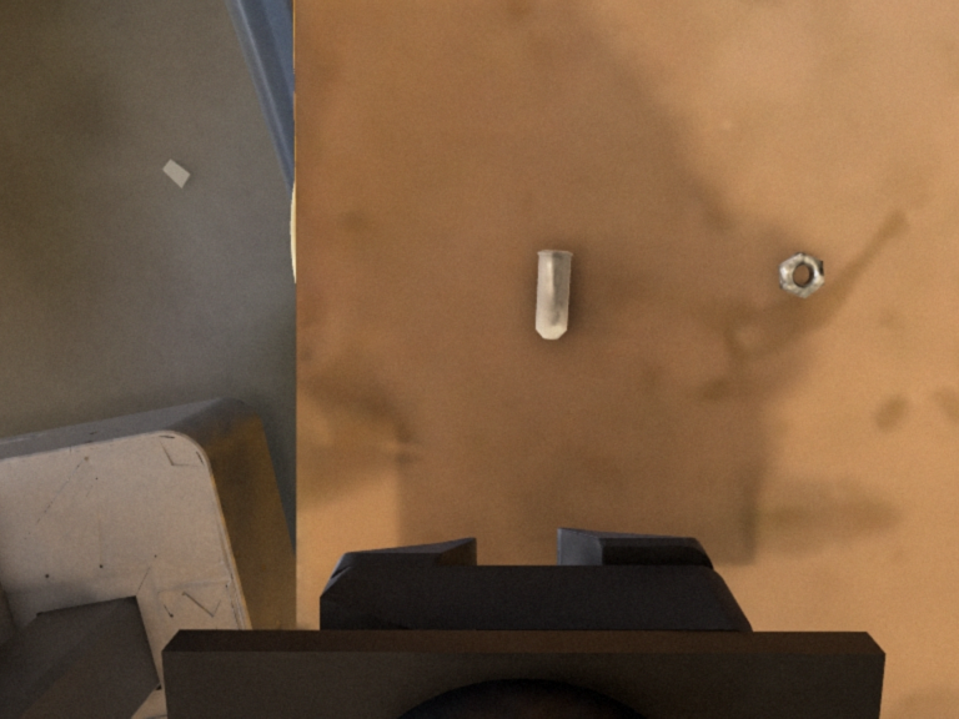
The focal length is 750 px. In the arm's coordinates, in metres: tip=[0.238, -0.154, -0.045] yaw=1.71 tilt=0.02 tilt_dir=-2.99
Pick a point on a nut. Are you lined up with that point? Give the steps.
Nut: pixel (789, 282)
Where the gripper would land: (516, 524)
Offset right in the image ~ 0.079 m
Offset up in the image ~ 0.076 m
Image right, in the arm's axes = (cos(yaw), sin(yaw)) = (cos(1.71), sin(1.71)) = (-0.139, 0.990)
Image up, in the arm's axes = (-sin(yaw), cos(yaw)) = (-0.990, -0.139)
Move = offset right * image right + offset up * image up = 0.079 * (-0.139, 0.990) + 0.076 * (-0.990, -0.139) = (-0.086, 0.068) m
Target = tip + move = (0.238, -0.154) + (-0.086, 0.068) = (0.152, -0.086) m
Distance to move = sqrt((-0.086)**2 + 0.068**2) = 0.110 m
Lined up (within 0.02 m)? 0.110 >= 0.02, so no
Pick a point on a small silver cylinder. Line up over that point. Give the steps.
Small silver cylinder: pixel (546, 291)
Where the gripper would land: (516, 524)
Offset right in the image ~ 0.008 m
Offset up in the image ~ 0.074 m
Image right, in the arm's axes = (cos(yaw), sin(yaw)) = (cos(1.71), sin(1.71)) = (-0.139, 0.990)
Image up, in the arm's axes = (-sin(yaw), cos(yaw)) = (-0.990, -0.139)
Move = offset right * image right + offset up * image up = 0.008 * (-0.139, 0.990) + 0.074 * (-0.990, -0.139) = (-0.074, -0.002) m
Target = tip + move = (0.238, -0.154) + (-0.074, -0.002) = (0.164, -0.156) m
Distance to move = sqrt((-0.074)**2 + (-0.002)**2) = 0.074 m
Lined up before the move (within 0.02 m)? 0.074 >= 0.02, so no
